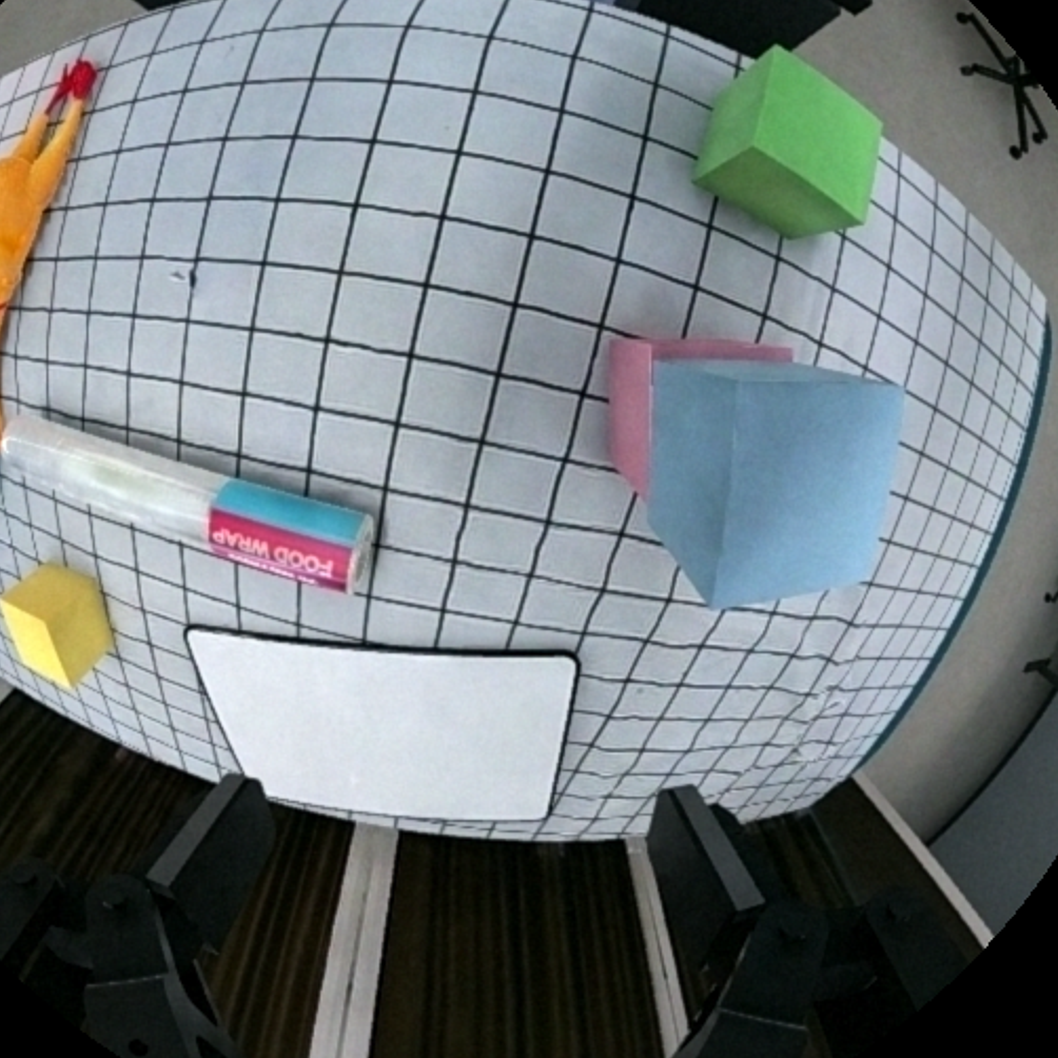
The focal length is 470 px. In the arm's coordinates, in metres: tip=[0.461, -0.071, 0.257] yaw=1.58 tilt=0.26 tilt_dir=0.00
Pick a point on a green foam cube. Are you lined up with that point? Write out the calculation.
Green foam cube: at (780, 142)
Spot straight below the gripper: (476, 500)
Error right in the picture ≈ 0.136 m
Error up in the picture ≈ 0.194 m
Picture right, in the arm's axes = (cos(yaw), sin(yaw)) = (cos(1.58), sin(1.58)) = (-0.009, 1.000)
Picture up, in the arm's axes = (-sin(yaw), cos(yaw)) = (-1.000, -0.009)
Move = error right · picture right + error up · picture up = 0.136 · (-0.009, 1.000) + 0.194 · (-1.000, -0.009) = (-0.195, 0.134) m
New position = tip + move = (0.461, -0.071) + (-0.195, 0.134) = (0.266, 0.063) m
Length of the move = √((-0.195)² + 0.134²) = 0.237 m
Lined up (within 0.02 m)? 0.237 ≥ 0.02, so no
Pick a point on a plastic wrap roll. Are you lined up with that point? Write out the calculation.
Plastic wrap roll: at (325, 553)
Spot straight below the gripper: (476, 500)
Error right in the picture ≈ -0.077 m
Error up in the picture ≈ -0.013 m
Picture right, in the arm's axes = (cos(yaw), sin(yaw)) = (cos(1.58), sin(1.58)) = (-0.009, 1.000)
Picture up, in the arm's axes = (-sin(yaw), cos(yaw)) = (-1.000, -0.009)
Move = error right · picture right + error up · picture up = -0.077 · (-0.009, 1.000) + (-0.013) · (-1.000, -0.009) = (0.014, -0.077) m
New position = tip + move = (0.461, -0.071) + (0.014, -0.077) = (0.475, -0.148) m
Length of the move = √(0.014² + (-0.077)²) = 0.078 m
Lined up (within 0.02 m)? 0.078 ≥ 0.02, so no
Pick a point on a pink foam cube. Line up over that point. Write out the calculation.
Pink foam cube: at (637, 357)
Spot straight below the gripper: (476, 500)
Error right in the picture ≈ 0.072 m
Error up in the picture ≈ 0.085 m
Picture right, in the arm's axes = (cos(yaw), sin(yaw)) = (cos(1.58), sin(1.58)) = (-0.009, 1.000)
Picture up, in the arm's axes = (-sin(yaw), cos(yaw)) = (-1.000, -0.009)
Move = error right · picture right + error up · picture up = 0.072 · (-0.009, 1.000) + 0.085 · (-1.000, -0.009) = (-0.086, 0.071) m
New position = tip + move = (0.461, -0.071) + (-0.086, 0.071) = (0.375, 0.000) m
Length of the move = √((-0.086)² + 0.071²) = 0.112 m
Lined up to begin with (within 0.02 m)? 0.112 ≥ 0.02, so no
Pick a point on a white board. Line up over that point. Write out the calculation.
White board: at (289, 692)
Spot straight below the gripper: (476, 500)
Error right in the picture ≈ -0.146 m
Error up in the picture ≈ -0.160 m
Picture right, in the arm's axes = (cos(yaw), sin(yaw)) = (cos(1.58), sin(1.58)) = (-0.009, 1.000)
Picture up, in the arm's axes = (-sin(yaw), cos(yaw)) = (-1.000, -0.009)
Move = error right · picture right + error up · picture up = -0.146 · (-0.009, 1.000) + (-0.160) · (-1.000, -0.009) = (0.161, -0.145) m
New position = tip + move = (0.461, -0.071) + (0.161, -0.145) = (0.622, -0.216) m
Length of the move = √(0.161² + (-0.145)²) = 0.217 m
Lined up to begin with (within 0.02 m)? 0.217 ≥ 0.02, so no
